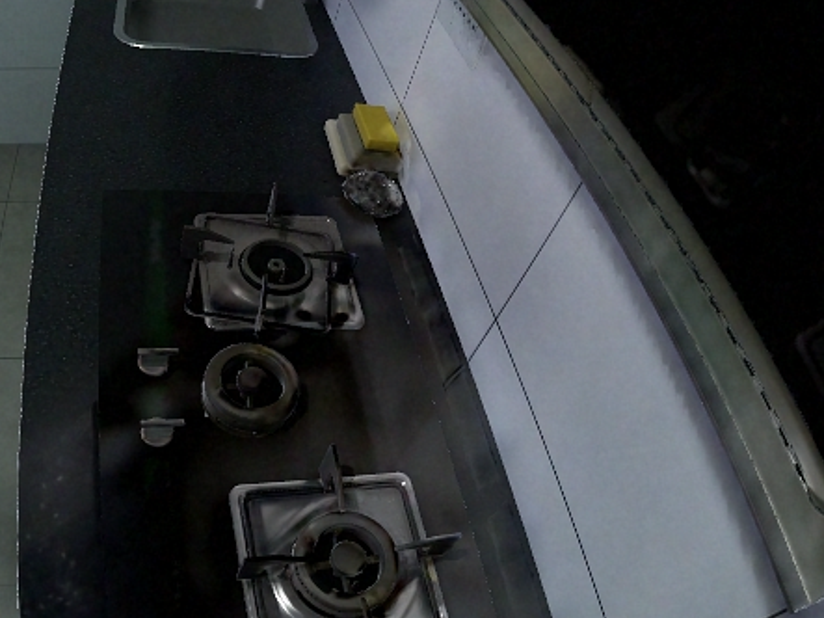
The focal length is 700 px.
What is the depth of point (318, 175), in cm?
107.3
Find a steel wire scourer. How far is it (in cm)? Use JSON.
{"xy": [371, 201], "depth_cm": 101.3}
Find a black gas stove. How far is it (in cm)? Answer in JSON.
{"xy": [352, 403], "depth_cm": 81.8}
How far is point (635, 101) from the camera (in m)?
0.397
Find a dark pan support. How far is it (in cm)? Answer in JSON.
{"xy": [443, 546], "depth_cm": 68.6}
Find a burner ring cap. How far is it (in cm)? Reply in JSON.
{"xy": [328, 522], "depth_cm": 67.5}
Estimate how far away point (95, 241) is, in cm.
89.1
